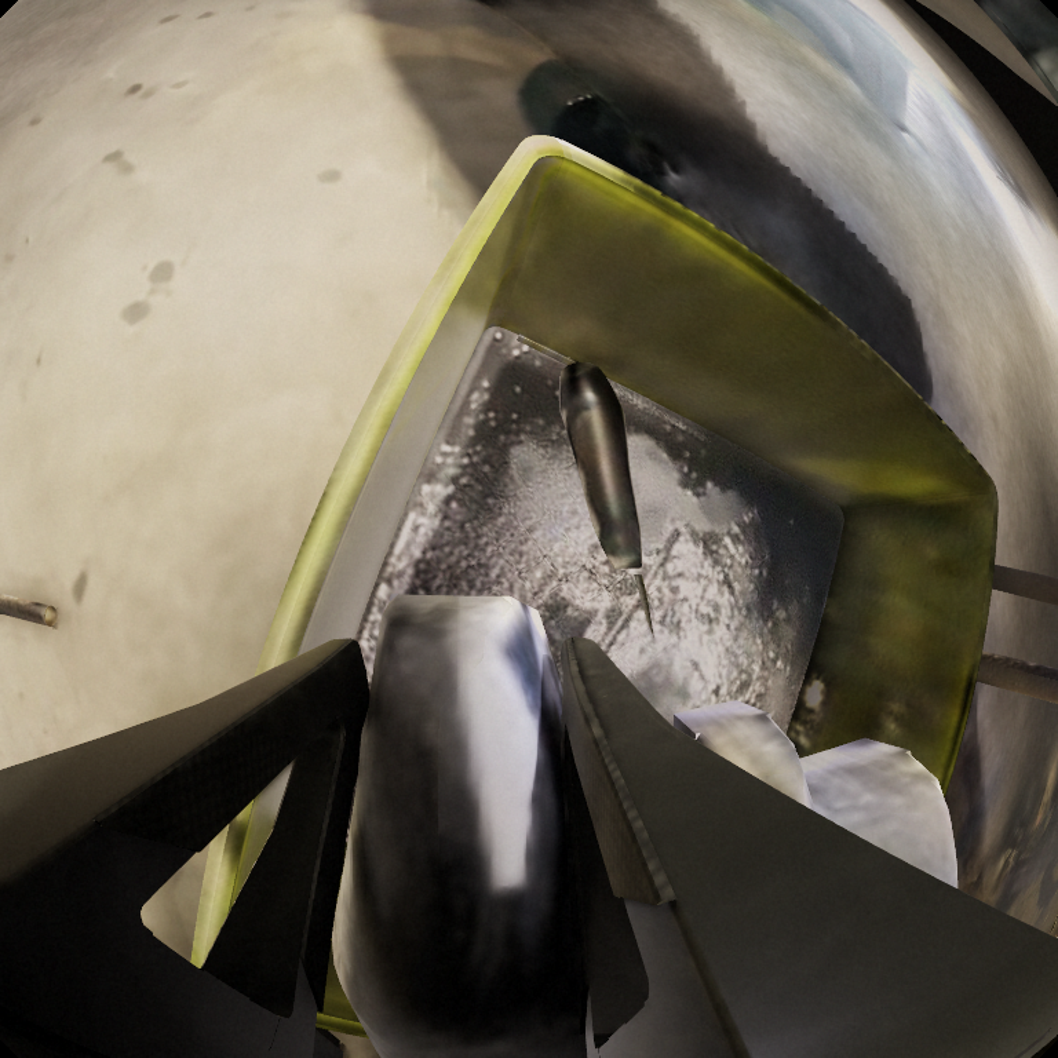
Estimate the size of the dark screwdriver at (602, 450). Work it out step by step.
Real span ≈ 13.2 cm
Opposite edges: (577, 362), (636, 568)
Span in the image = √((636 - 577)² + (568 - 362)²) = 214 px
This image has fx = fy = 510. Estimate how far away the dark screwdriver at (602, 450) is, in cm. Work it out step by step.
Distance from the camera = focal length × real span / span in the image = 510 × 13.2 / 214 = 31.5 cm
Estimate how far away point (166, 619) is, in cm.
24.7
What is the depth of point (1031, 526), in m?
0.54
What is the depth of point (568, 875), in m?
0.07
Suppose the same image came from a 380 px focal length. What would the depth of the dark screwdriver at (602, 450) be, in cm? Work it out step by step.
Distance from the camera = focal length × real span / span in the image = 380 × 13.2 / 214 = 23.4 cm
